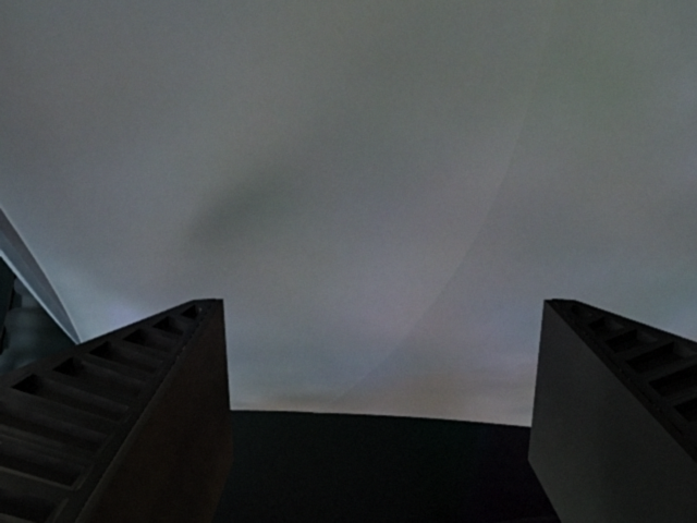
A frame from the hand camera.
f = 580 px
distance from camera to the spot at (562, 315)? approx. 78mm
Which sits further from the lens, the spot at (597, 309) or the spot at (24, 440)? the spot at (597, 309)
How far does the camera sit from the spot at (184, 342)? approx. 70mm
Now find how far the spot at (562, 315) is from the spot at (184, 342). approx. 50mm
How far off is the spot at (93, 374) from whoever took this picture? approx. 65mm
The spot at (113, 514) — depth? approx. 46mm
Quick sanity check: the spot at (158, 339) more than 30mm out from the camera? yep
